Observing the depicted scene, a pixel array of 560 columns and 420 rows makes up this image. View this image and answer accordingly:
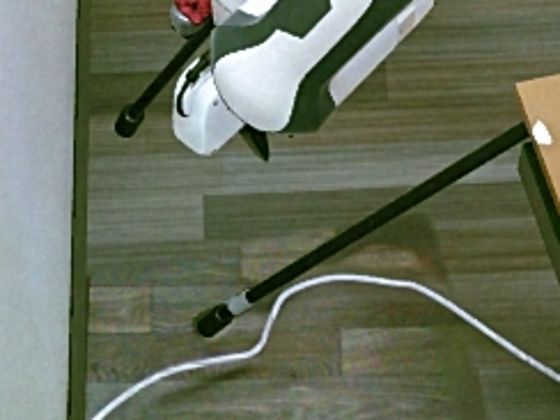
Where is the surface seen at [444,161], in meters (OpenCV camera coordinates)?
(0.228, -0.067, 2.363)

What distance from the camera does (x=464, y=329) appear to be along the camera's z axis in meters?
2.26

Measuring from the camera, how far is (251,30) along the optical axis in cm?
112.2

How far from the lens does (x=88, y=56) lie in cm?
243.1

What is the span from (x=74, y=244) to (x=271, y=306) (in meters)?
0.28

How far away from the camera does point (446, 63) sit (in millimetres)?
2428

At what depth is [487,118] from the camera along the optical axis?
2.39 metres

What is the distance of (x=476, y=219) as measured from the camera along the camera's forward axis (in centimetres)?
232.5

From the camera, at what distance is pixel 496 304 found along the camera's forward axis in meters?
2.27

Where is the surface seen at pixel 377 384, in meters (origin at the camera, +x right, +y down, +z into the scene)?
(0.127, 0.227, 2.232)

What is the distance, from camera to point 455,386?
2.23 meters

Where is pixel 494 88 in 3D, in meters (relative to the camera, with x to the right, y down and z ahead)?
(0.304, -0.172, 2.409)

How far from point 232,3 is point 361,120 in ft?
3.75

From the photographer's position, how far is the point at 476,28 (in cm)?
245.0
